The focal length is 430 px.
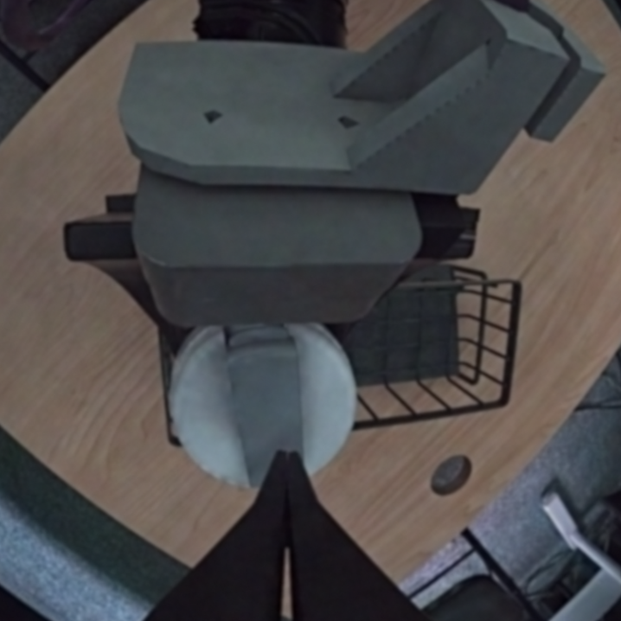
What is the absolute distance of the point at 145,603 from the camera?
1050 millimetres

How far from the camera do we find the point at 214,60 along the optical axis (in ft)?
0.203

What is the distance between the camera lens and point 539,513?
1343mm

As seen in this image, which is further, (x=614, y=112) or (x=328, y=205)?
(x=614, y=112)

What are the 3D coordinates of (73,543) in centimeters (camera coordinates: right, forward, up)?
(-65.4, 95.9, -66.5)

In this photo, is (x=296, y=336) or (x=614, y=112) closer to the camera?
(x=296, y=336)

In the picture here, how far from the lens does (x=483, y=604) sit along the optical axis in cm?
73.9

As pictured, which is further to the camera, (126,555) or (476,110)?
(126,555)

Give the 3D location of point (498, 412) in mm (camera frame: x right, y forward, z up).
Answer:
(195, 411, -107)

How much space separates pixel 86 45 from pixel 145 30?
0.701 metres

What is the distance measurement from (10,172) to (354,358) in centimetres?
30.0

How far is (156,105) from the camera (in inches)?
2.16

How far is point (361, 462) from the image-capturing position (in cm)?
38.3

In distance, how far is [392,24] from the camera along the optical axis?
0.308 m

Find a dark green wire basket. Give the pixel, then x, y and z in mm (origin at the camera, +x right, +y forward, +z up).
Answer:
[403, 326], at (73, 332, -13)

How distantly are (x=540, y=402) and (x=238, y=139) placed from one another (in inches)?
18.54

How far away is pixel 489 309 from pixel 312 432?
0.872 ft

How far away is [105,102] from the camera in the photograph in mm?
272
